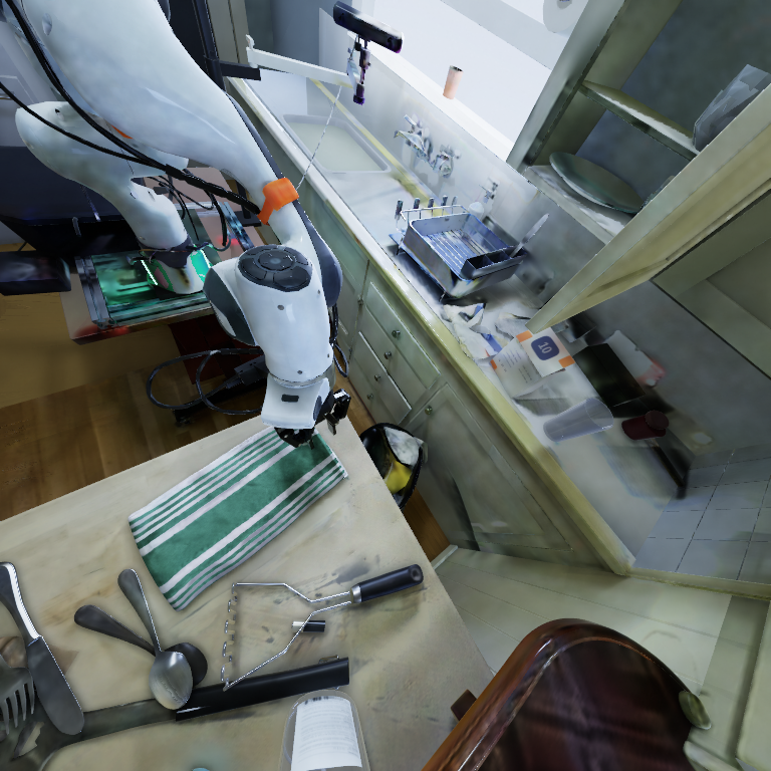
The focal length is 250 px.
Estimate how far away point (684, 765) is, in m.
0.31
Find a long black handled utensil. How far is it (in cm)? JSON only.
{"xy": [104, 718], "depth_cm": 31.8}
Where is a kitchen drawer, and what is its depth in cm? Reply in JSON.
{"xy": [404, 334], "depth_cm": 93.6}
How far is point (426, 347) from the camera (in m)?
0.86
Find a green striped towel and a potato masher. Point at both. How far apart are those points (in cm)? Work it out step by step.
Green striped towel: pixel (279, 482), depth ~ 48.3 cm
Potato masher: pixel (396, 576), depth ~ 44.0 cm
Offset in the image plane ~ 26.4 cm
Depth offset = 48.3 - 44.0 = 4.3 cm
Total distance = sqrt(offset in the image plane**2 + depth offset**2) = sqrt(26.4**2 + 4.3**2) = 26.7 cm
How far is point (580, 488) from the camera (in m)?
0.65
